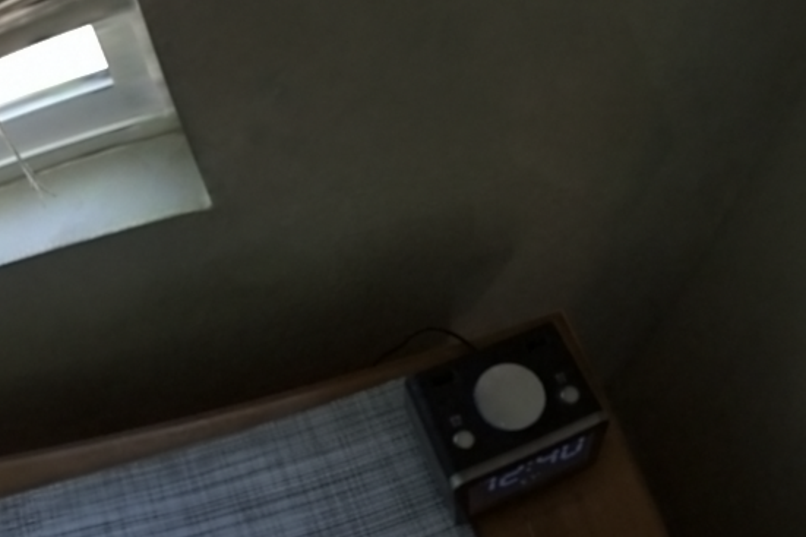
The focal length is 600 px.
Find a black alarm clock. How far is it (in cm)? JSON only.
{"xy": [501, 410], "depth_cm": 31.0}
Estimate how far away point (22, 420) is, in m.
0.477
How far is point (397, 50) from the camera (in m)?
0.294
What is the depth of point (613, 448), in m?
0.358
